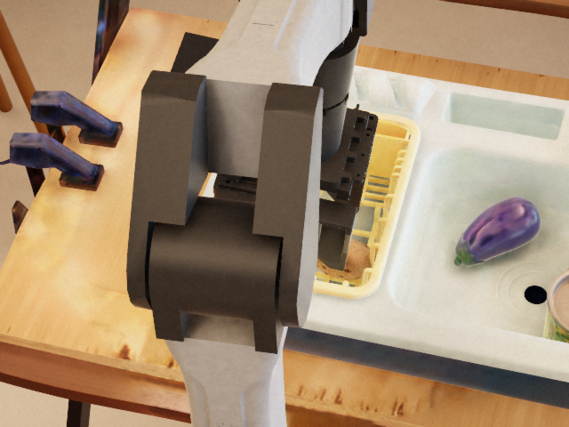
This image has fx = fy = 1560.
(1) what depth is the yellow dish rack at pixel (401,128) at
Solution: Depth: 1.25 m.
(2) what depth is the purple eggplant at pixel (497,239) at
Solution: Depth: 1.22 m.
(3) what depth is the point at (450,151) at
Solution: Depth: 1.24 m.
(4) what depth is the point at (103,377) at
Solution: Depth: 1.23 m.
